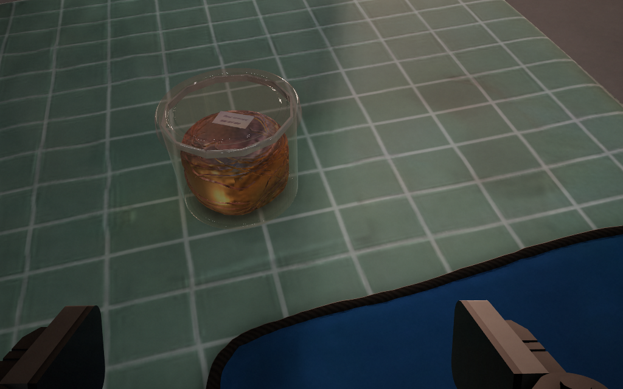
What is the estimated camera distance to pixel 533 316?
11.94 inches

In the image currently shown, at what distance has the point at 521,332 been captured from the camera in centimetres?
13.4

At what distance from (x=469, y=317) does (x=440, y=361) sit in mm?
164

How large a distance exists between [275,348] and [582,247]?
7.13 inches

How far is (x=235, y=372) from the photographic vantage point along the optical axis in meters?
0.289

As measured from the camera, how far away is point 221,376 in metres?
0.289

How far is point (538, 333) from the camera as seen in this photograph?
29.6 cm

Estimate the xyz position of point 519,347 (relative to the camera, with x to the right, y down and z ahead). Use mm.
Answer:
(41, 31, 119)

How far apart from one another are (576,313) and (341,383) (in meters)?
0.126

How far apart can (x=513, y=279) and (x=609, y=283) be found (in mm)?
49

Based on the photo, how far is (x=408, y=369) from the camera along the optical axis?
0.284 metres

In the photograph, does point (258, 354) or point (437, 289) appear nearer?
point (258, 354)

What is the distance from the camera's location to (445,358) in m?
0.288

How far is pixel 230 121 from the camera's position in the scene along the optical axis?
334 millimetres

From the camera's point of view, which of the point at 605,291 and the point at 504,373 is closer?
the point at 504,373

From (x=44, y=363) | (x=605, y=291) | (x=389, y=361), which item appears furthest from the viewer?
(x=605, y=291)

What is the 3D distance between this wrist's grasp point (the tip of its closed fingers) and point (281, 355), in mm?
149

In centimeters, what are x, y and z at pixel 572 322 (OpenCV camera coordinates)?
(13.2, 6.4, 30.0)

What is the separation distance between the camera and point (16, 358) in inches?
4.77

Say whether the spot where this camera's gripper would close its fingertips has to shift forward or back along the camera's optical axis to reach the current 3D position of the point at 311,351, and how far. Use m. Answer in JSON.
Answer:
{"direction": "forward", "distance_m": 0.142}

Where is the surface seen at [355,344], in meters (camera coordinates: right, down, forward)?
(0.022, 0.075, 0.295)

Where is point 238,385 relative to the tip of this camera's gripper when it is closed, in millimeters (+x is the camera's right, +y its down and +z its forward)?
(-27, 57, 132)

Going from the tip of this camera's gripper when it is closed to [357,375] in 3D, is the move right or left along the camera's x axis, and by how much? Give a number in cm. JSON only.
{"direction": "right", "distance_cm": 3.0}

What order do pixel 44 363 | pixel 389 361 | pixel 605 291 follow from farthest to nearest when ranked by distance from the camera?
pixel 605 291 → pixel 389 361 → pixel 44 363

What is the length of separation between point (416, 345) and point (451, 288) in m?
0.043

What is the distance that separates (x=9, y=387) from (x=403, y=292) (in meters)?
0.240
